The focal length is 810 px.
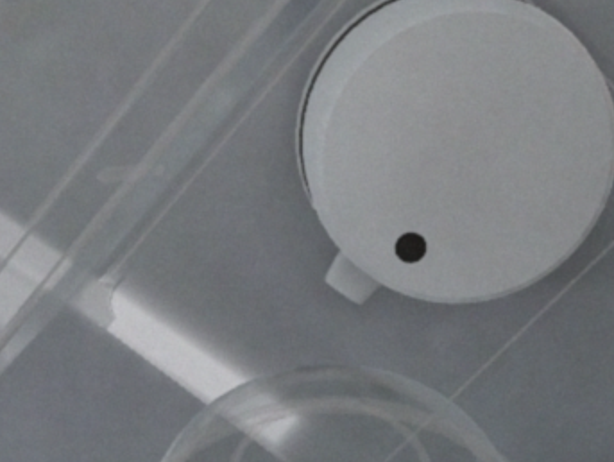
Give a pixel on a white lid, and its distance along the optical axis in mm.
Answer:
(403, 131), 217 mm

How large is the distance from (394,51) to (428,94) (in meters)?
0.014

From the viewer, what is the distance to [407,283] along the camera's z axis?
230 millimetres

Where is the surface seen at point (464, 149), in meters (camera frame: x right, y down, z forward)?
(0.042, -0.022, 0.218)

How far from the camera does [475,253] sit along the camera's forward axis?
0.744ft

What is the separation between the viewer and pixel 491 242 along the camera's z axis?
226mm

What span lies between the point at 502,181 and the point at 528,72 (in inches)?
1.15

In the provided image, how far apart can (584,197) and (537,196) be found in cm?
1.3

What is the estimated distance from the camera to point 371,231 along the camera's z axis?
22.5 centimetres

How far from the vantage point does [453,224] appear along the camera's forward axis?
8.83 inches

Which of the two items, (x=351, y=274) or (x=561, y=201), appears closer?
(x=561, y=201)

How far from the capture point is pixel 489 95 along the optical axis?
0.704 feet

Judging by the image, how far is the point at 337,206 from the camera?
0.223m

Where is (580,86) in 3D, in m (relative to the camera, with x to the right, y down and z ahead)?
(0.072, -0.038, 0.214)

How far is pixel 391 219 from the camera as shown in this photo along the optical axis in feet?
0.735

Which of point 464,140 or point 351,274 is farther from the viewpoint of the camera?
point 351,274
